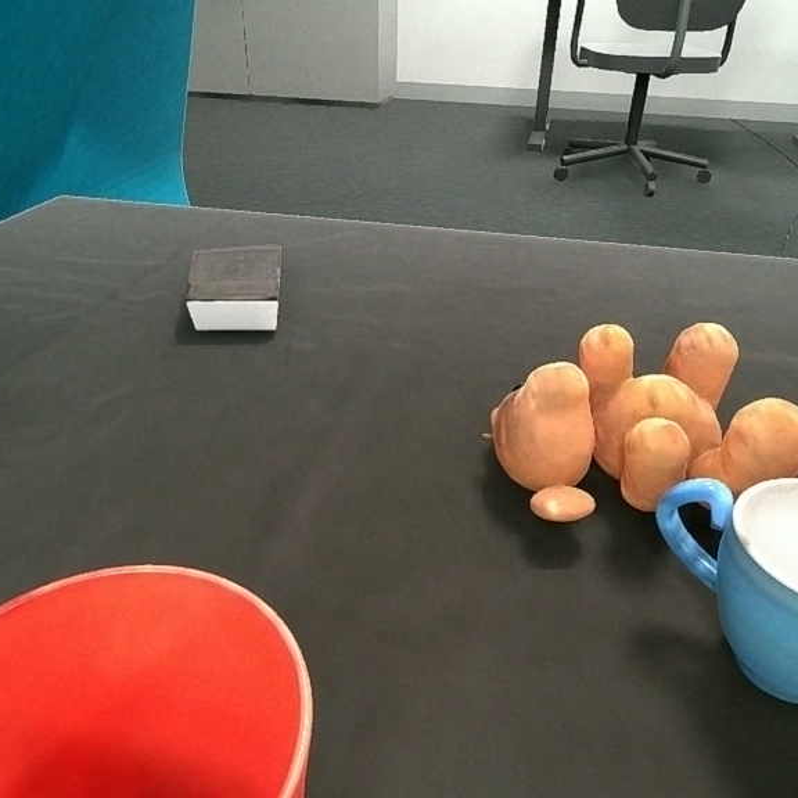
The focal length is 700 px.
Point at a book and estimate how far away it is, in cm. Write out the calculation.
Pixel: (240, 284)
Endpoints: (187, 286), (279, 286)
Size in pixels = 279 − 187 = 92 px
Actual size ≈ 5.6 cm
Depth = focal length × actual size / size in pixels = 700 × 5.6 / 92 = 42.6 cm
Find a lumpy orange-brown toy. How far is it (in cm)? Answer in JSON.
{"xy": [622, 430], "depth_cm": 29.4}
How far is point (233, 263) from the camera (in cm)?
46.5
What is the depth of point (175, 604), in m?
0.156
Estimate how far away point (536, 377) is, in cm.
29.0
